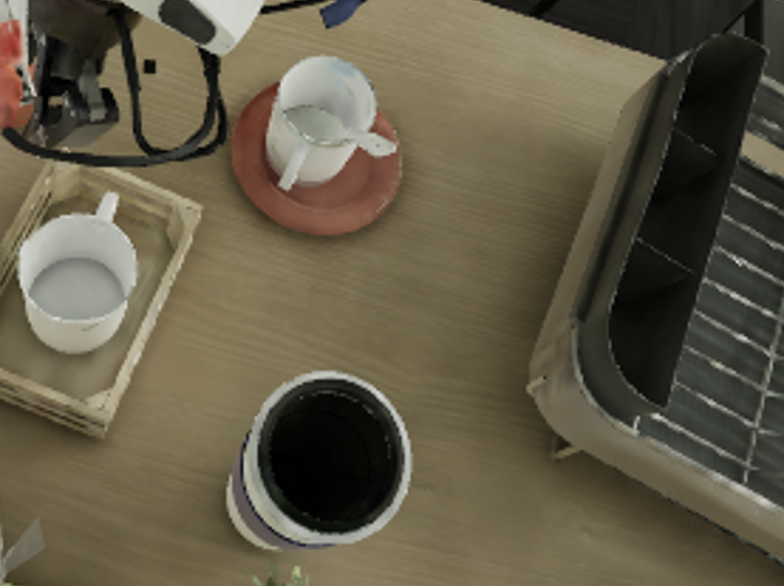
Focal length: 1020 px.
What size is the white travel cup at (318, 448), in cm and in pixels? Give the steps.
Actual span ≈ 9.1 cm
Opposite edges: (318, 371), (318, 548)
Span in pixels = 548 - 371 = 177 px
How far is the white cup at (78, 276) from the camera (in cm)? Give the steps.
Actual span ≈ 9.0 cm
Opposite edges: (61, 218), (99, 345)
Span in pixels = √((99 - 61)² + (345 - 218)²) = 133 px
Depth = focal length · actual span / span in pixels = 1020 · 9.0 / 133 = 69.0 cm
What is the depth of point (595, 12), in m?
1.959
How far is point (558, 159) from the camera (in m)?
0.858
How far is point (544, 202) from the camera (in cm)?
83.7
